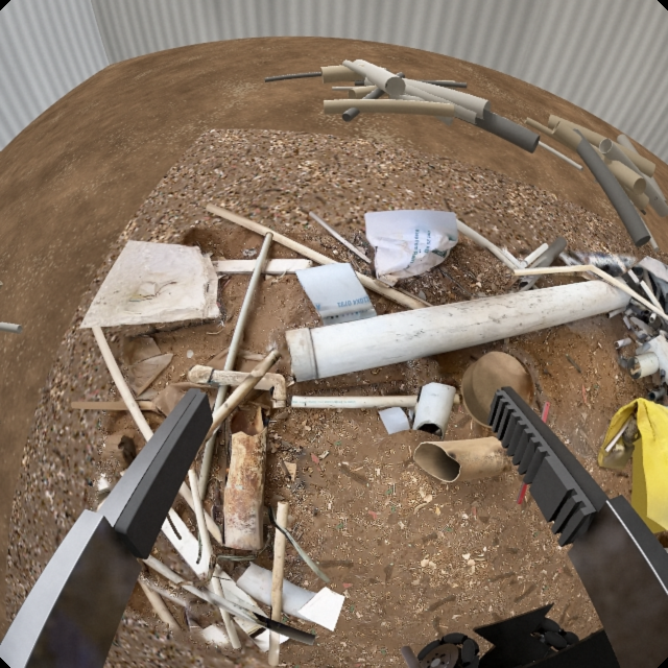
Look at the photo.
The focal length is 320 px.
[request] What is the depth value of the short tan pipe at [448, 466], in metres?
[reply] 0.662m
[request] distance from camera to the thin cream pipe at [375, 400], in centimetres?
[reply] 70.5cm
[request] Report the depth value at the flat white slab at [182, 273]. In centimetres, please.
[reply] 81.8cm
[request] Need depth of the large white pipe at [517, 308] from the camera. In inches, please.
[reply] 28.5in
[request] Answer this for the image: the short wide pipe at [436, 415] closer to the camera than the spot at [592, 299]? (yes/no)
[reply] yes
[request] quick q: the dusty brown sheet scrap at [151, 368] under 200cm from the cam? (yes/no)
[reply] yes
